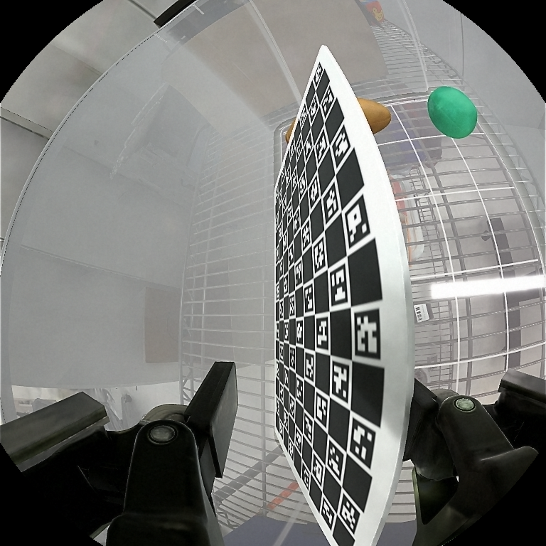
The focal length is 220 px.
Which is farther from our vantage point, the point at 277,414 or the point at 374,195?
the point at 277,414

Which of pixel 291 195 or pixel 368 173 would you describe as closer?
pixel 368 173

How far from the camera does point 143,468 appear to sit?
2.0cm

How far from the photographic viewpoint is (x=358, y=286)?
0.242 ft

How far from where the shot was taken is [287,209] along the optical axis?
0.195 meters

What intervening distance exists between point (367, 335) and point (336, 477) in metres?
0.070

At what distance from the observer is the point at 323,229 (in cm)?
10.8

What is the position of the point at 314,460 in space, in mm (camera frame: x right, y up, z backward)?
(23, -105, -91)

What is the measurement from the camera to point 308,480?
3.66 inches

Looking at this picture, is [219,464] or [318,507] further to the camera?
[318,507]

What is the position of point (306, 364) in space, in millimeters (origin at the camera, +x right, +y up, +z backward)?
(20, -55, -124)

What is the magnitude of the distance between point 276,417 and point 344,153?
0.779 ft

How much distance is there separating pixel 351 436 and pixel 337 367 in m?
0.030

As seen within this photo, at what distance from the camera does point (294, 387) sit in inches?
5.70

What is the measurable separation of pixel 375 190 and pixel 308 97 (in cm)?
12.6

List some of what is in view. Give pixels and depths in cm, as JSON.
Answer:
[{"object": "green egg-shaped toy", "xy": [461, 124], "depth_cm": 13.6}]

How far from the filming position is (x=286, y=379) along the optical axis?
0.169m

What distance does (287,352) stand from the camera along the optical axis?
0.173m
